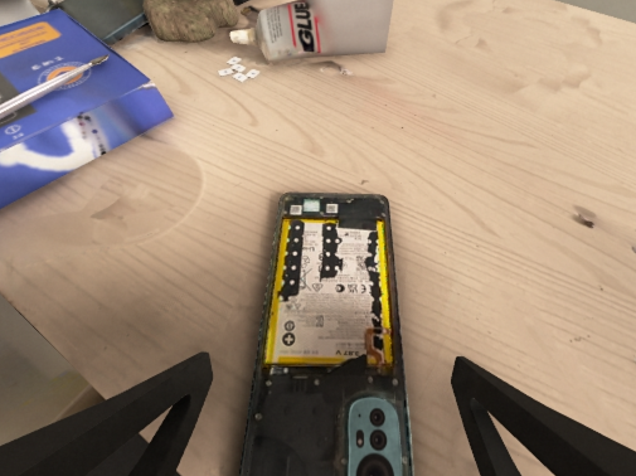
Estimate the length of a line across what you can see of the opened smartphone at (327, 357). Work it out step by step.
Real span ≈ 7.4 cm
Edge pixels: (255, 357), (403, 357)
Span in the image = 403 - 255 = 148 px
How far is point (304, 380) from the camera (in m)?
0.121
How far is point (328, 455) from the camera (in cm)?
10.8
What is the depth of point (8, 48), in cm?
19.5
